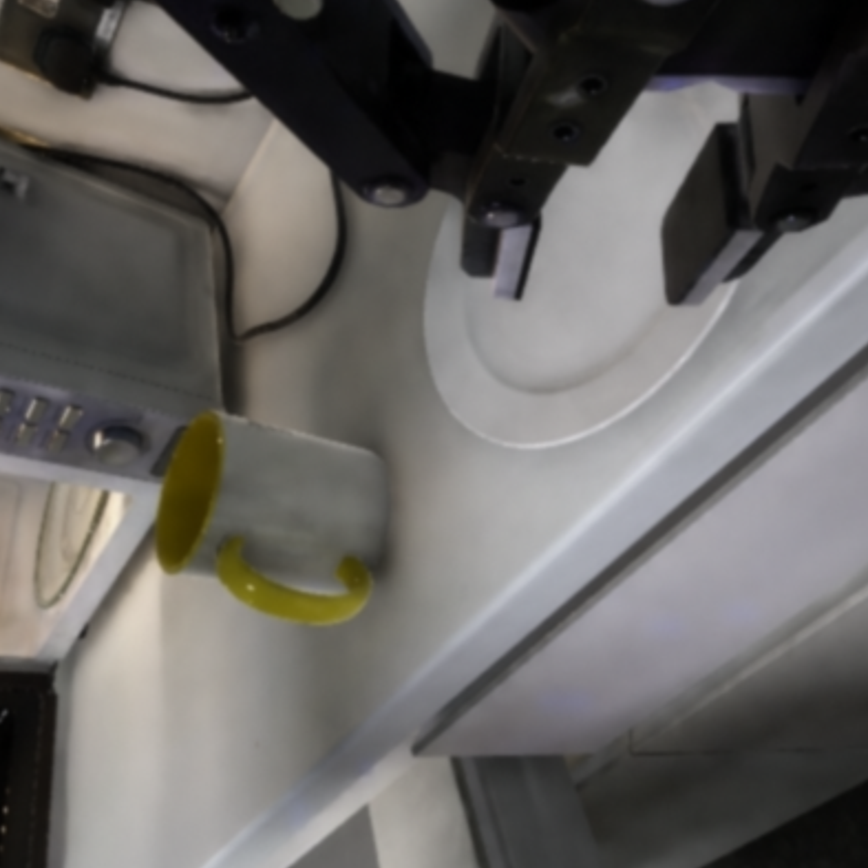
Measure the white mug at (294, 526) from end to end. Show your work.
Actual size ≈ 12.3 cm
Edge pixels: (161, 492), (381, 549)
Size in the image = √((381 − 161)² + (549 − 492)²) = 227 px
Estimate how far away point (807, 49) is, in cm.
8.4
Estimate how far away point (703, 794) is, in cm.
66.0
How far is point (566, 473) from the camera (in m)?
0.294
